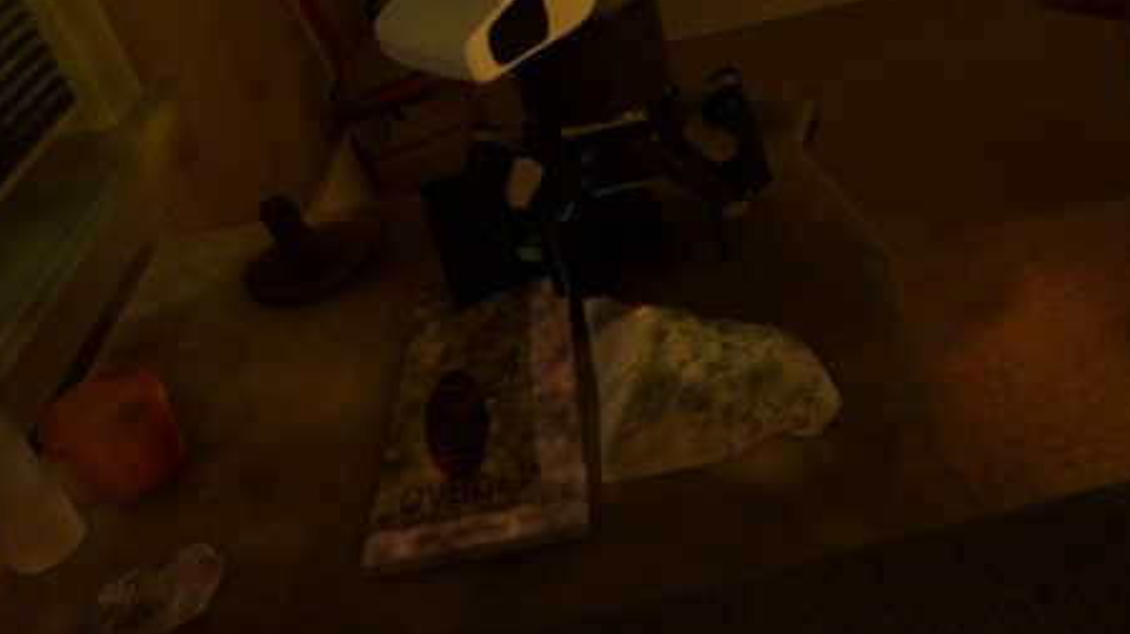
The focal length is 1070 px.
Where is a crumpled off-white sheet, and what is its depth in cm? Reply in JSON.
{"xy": [695, 398], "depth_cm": 58.1}
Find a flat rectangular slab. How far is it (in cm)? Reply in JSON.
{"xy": [451, 431], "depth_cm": 61.0}
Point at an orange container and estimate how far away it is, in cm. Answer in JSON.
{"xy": [111, 446], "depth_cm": 60.9}
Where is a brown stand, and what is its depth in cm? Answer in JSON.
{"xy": [285, 260], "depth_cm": 79.3}
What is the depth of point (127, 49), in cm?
133.4
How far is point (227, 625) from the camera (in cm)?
53.9
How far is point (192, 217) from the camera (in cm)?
141.5
